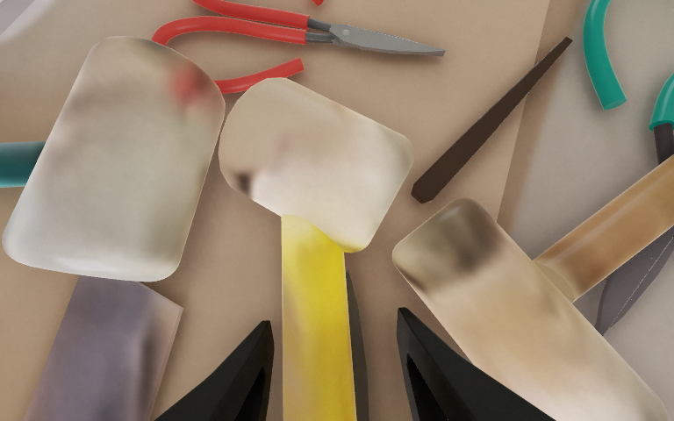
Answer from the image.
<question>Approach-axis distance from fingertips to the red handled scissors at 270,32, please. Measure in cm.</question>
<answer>9.8 cm</answer>
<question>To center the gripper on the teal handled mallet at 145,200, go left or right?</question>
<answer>left</answer>
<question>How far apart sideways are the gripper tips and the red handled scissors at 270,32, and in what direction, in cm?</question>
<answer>3.1 cm left</answer>
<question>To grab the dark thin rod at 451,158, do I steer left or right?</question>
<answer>right</answer>
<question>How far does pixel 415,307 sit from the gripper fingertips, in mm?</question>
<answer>36 mm</answer>
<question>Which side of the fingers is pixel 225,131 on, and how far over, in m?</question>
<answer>0.035 m left</answer>
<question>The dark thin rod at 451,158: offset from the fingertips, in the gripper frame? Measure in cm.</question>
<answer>5.5 cm right, 5.1 cm up, 4.9 cm forward</answer>
